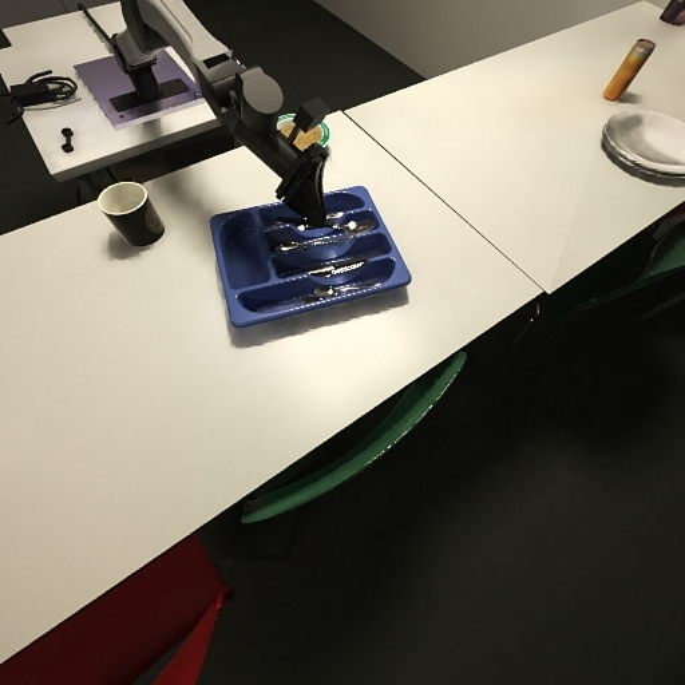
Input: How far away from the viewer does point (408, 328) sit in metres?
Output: About 0.658 metres.
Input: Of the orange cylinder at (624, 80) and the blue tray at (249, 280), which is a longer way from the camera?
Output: The orange cylinder is the more distant one.
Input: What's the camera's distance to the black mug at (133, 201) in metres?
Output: Estimated at 0.723 metres.
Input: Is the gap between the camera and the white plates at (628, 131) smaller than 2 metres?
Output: yes
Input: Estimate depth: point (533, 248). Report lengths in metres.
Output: 0.764 metres from the camera.
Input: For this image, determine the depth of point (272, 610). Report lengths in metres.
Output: Point (272, 610) sits about 1.044 metres away.
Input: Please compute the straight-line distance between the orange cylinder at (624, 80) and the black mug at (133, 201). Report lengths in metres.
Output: Approximately 1.363 metres.
